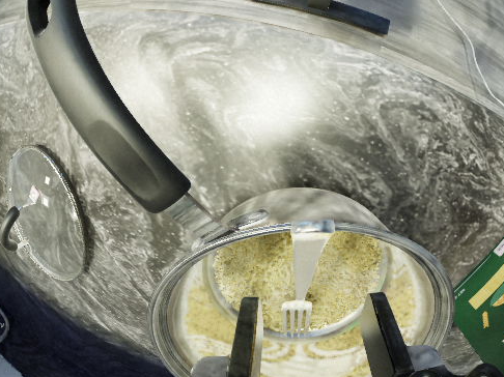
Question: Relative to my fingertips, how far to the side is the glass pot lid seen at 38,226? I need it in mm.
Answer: My estimate is 274 millimetres left.

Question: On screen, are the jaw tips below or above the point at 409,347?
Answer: In the photo, the jaw tips are above the point at 409,347.

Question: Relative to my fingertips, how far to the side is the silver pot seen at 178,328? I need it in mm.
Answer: My estimate is 81 millimetres left.

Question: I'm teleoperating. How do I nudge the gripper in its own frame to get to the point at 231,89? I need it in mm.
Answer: The gripper should go 51 millimetres left, 81 millimetres up and 118 millimetres forward.

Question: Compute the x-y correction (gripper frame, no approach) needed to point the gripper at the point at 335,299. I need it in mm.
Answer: To line the gripper up with the point at 335,299 in its own frame, it should move 33 millimetres right and 94 millimetres down.

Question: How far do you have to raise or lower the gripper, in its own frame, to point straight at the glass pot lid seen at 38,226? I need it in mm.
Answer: Move the gripper 29 millimetres down.

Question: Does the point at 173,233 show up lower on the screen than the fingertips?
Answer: No.

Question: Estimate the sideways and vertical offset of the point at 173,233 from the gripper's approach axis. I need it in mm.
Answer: Aligning the claw with the point at 173,233 in the tool frame takes 109 millimetres left and 35 millimetres down.

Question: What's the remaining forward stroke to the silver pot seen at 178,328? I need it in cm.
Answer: Roughly 2.2 centimetres.

